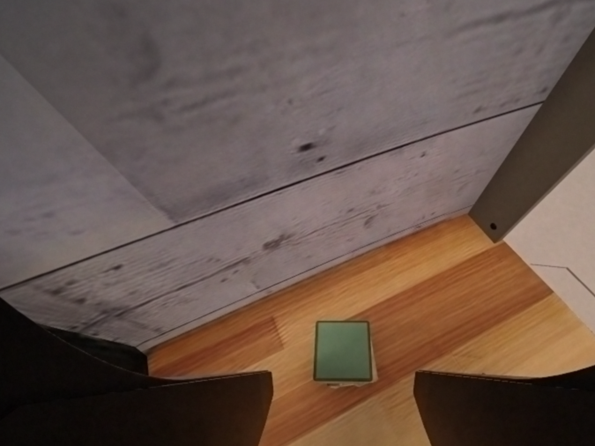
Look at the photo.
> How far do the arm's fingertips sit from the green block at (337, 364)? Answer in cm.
2.4 cm
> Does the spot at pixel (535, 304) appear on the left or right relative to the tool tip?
right
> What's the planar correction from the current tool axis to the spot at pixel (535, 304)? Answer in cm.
right by 17.0 cm / down by 3.4 cm
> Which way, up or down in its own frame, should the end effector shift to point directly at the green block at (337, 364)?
down
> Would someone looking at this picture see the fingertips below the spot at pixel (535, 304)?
yes
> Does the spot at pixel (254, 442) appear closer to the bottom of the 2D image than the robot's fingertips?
yes
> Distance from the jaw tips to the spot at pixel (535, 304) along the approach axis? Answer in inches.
4.6 in
